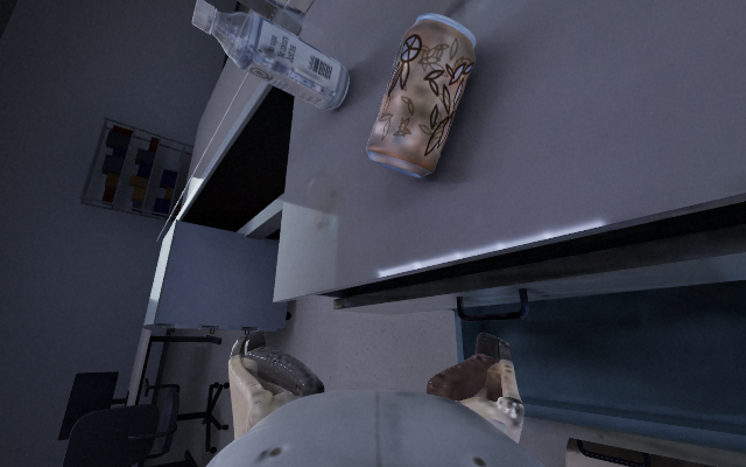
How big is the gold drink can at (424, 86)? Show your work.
Real size ≈ 12.0 cm
Edges: (393, 170), (450, 18)
Size in the image = √((450 - 393)² + (170 - 18)²) = 162 px
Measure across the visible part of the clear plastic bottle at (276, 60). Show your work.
Real size ≈ 6.8 cm
Edges: (266, 81), (290, 32)
Size in the image = √((290 - 266)² + (81 - 32)²) = 55 px
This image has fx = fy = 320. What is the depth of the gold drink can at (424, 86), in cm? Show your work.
Depth = focal length × real size / size in the image = 320 × 12.0 / 162 = 23.7 cm
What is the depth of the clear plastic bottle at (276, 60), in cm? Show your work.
Depth = focal length × real size / size in the image = 320 × 6.8 / 55 = 39.6 cm
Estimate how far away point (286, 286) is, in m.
0.50
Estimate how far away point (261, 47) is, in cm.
39.0
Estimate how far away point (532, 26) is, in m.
0.24
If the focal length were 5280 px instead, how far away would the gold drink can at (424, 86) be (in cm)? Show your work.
Depth = focal length × real size / size in the image = 5280 × 12.0 / 162 = 391.1 cm
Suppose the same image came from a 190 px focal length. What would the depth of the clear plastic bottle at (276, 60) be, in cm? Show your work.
Depth = focal length × real size / size in the image = 190 × 6.8 / 55 = 23.5 cm
